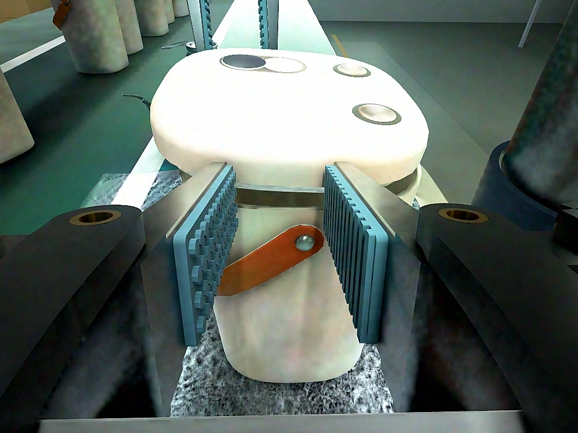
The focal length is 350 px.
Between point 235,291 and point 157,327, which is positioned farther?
point 235,291

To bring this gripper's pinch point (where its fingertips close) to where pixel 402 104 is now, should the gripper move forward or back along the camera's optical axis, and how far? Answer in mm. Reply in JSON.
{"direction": "forward", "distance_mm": 32}

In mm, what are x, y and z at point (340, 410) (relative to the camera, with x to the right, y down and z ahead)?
(33, 125, 223)

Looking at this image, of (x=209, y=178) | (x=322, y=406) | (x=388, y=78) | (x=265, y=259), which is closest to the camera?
(x=209, y=178)

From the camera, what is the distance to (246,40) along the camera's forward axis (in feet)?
3.425

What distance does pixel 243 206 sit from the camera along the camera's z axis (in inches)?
5.24

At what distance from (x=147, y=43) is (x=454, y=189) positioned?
1.517m

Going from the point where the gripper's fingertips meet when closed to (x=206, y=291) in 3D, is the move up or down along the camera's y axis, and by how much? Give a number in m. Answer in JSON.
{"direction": "down", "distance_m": 0.020}

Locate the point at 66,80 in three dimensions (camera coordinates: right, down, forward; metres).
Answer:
(-0.494, -0.301, 0.767)

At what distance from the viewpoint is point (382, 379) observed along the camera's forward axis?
23.9 centimetres

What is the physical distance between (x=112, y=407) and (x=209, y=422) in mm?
36

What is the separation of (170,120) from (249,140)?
1.15 inches

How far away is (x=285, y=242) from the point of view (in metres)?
0.139

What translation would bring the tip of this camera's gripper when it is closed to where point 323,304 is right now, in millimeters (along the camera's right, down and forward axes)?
(20, 50, 60)

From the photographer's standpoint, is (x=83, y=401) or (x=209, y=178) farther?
(x=209, y=178)

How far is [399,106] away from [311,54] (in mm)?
70

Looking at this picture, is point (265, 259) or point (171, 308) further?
point (265, 259)

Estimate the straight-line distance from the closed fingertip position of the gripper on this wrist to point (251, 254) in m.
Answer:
0.039

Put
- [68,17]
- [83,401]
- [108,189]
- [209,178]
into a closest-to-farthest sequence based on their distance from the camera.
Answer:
[83,401] → [209,178] → [108,189] → [68,17]

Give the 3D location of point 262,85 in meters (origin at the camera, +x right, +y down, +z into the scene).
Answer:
(-0.012, -0.058, 0.154)

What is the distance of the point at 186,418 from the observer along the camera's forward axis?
0.88 inches

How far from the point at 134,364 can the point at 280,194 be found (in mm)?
218

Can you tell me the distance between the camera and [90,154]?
0.513m

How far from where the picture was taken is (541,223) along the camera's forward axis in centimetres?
24.8

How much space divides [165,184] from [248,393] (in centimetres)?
27.6

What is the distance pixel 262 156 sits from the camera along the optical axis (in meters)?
0.110

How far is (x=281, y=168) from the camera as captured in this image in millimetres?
113
